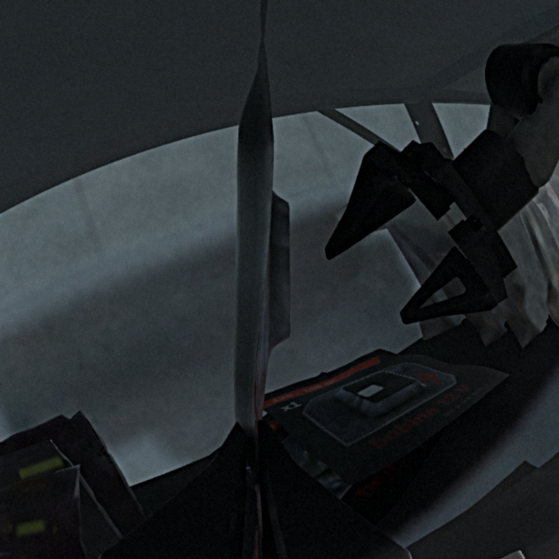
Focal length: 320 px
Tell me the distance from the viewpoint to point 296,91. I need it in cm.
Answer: Approx. 35.4 cm
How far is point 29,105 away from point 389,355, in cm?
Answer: Approx. 48.8 cm
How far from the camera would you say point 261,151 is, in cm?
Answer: Approx. 8.8 cm
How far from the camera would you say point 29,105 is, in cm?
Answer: Approx. 16.1 cm
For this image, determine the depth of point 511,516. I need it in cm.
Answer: Approx. 10.8 cm
